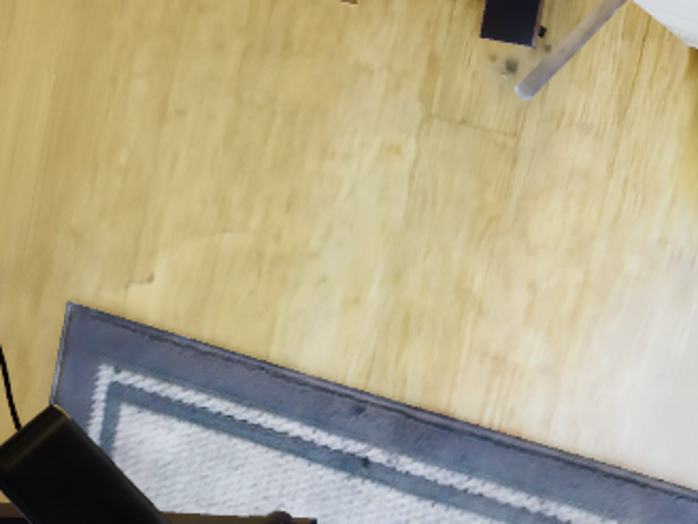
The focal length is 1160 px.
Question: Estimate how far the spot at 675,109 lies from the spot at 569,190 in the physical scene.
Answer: 0.18 m

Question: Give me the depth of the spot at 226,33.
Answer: 1.74 m

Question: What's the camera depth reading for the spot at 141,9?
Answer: 1.79 m

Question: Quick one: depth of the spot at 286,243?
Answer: 1.74 m

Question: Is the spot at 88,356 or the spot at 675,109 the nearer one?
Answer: The spot at 675,109

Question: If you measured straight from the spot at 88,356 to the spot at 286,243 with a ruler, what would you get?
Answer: 0.38 m

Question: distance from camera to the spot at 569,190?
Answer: 1.57 m

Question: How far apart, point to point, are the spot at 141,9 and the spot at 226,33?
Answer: 0.15 m

